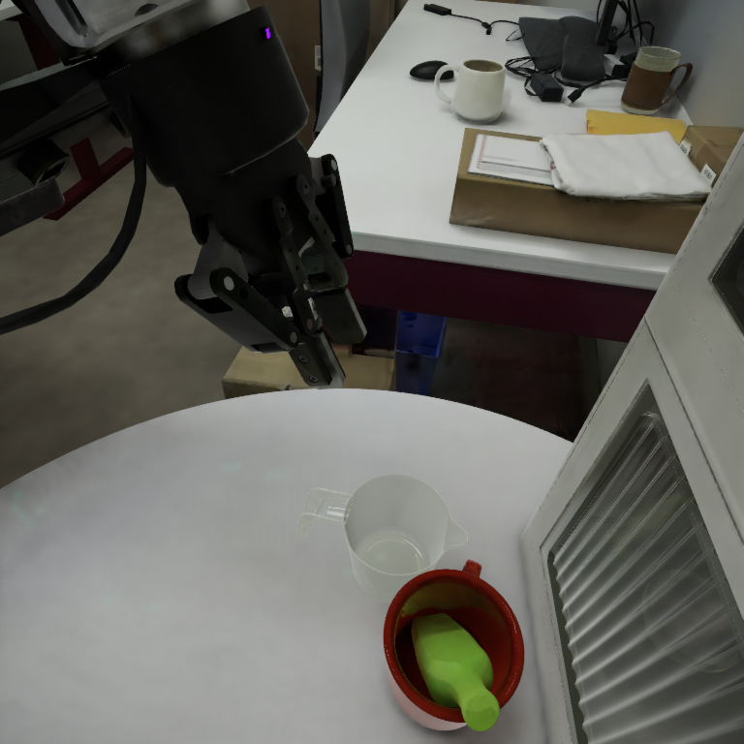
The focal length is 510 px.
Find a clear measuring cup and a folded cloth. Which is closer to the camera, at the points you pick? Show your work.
Clear measuring cup: at (383, 532), depth ≈ 46.4 cm
Folded cloth: at (608, 168), depth ≈ 75.7 cm
Compare the depths: 46.4 < 75.7
Closer: clear measuring cup
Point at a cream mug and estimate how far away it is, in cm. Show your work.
Pixel: (473, 107)
Opposite edges: (434, 86), (503, 93)
Apparent size = √((503 − 434)² + (93 − 86)²) = 69 px
Real size ≈ 15.1 cm
Distance from the camera = focal length × real size / apparent size = 510 × 15.1 / 69 = 111.6 cm
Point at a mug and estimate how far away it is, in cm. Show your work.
Pixel: (656, 65)
Opposite edges: (629, 73), (678, 91)
Apparent size = √((678 − 629)² + (91 − 73)²) = 52 px
Real size ≈ 11.0 cm
Distance from the camera = focal length × real size / apparent size = 510 × 11.0 / 52 = 107.9 cm
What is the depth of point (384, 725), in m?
0.368
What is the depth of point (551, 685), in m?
0.365
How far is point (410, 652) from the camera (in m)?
0.398
